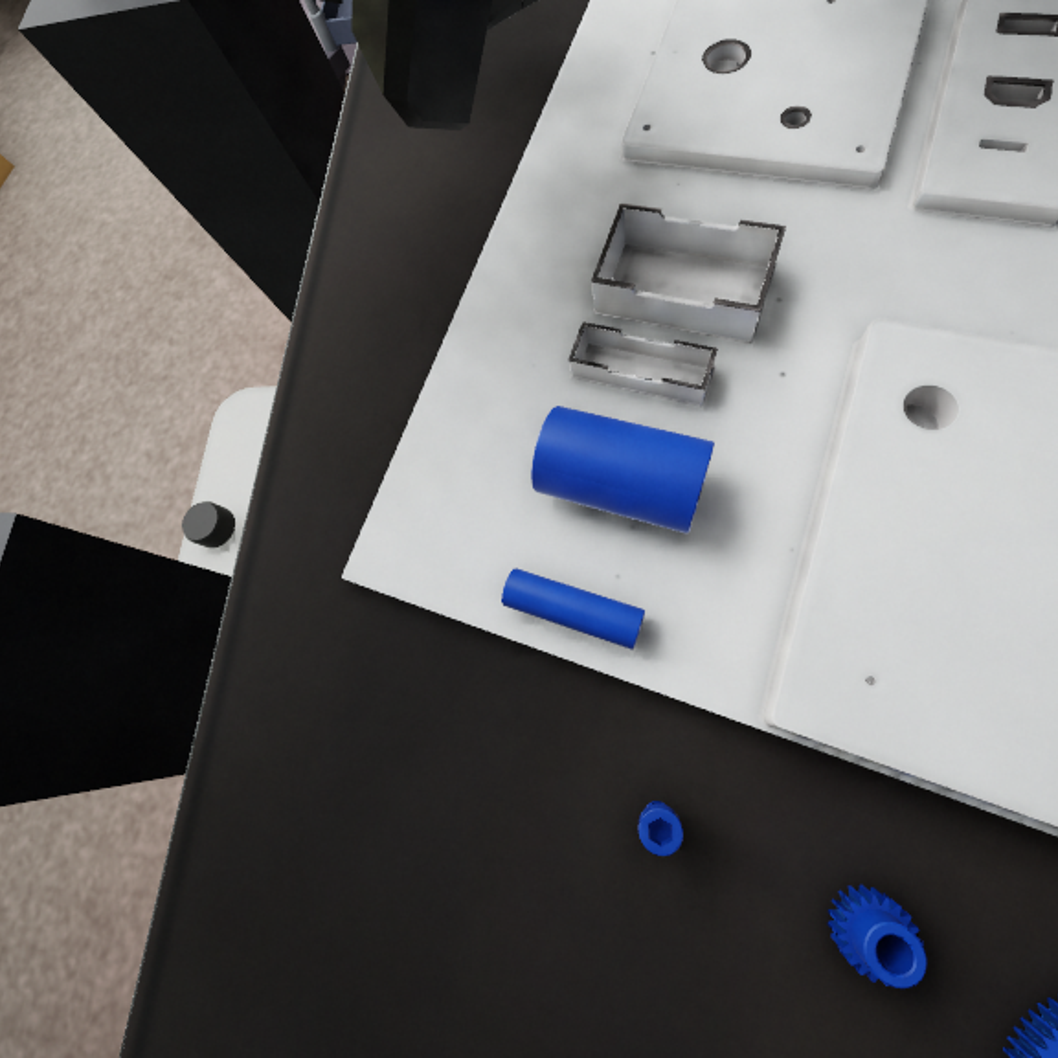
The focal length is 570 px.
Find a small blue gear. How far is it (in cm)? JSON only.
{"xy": [904, 961], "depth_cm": 15.8}
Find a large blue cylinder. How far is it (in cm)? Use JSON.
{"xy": [632, 480], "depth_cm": 18.9}
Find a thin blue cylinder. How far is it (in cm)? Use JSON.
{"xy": [559, 610], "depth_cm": 19.8}
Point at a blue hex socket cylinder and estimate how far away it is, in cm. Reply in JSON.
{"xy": [652, 829], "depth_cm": 17.1}
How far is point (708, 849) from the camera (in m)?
0.188
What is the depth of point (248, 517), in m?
0.256
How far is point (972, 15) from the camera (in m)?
0.243
